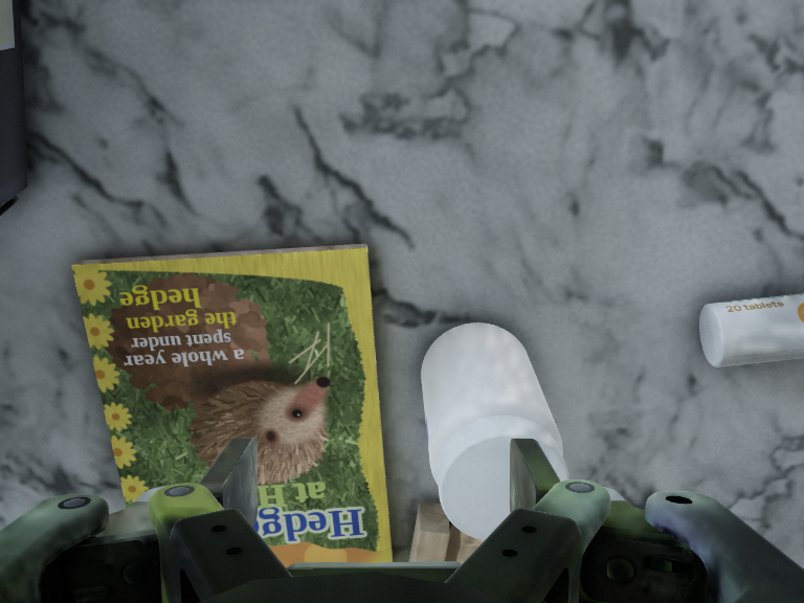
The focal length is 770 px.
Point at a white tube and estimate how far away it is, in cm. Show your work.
Location: (767, 337)
Edge pixels: (750, 299), (757, 363)
Apparent size = √((757 − 750)² + (363 − 299)²) = 64 px
Actual size ≈ 2.8 cm
Depth = focal length × actual size ÷ apparent size = 770 × 2.8 ÷ 64 = 33.7 cm
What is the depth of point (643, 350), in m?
0.362
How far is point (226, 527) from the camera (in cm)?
12.6
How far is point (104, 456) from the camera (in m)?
0.376
